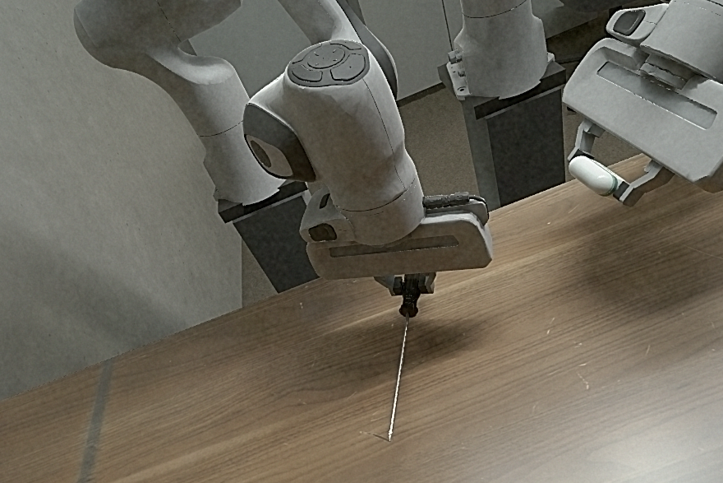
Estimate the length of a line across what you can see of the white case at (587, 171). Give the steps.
Physical size ≈ 5.4 cm
Opposite edges: (571, 160), (615, 190)
Size in pixels = sqrt((615 - 571)^2 + (190 - 160)^2) = 53 px
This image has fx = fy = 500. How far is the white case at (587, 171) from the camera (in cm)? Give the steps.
Distance = focal length * physical size / size in pixels = 500 * 5.4 / 53 = 50.9 cm
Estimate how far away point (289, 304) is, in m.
0.736
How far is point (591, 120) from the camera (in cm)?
51.6
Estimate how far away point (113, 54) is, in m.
0.729
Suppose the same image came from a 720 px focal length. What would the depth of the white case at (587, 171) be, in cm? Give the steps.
Distance = focal length * physical size / size in pixels = 720 * 5.4 / 53 = 73.4 cm
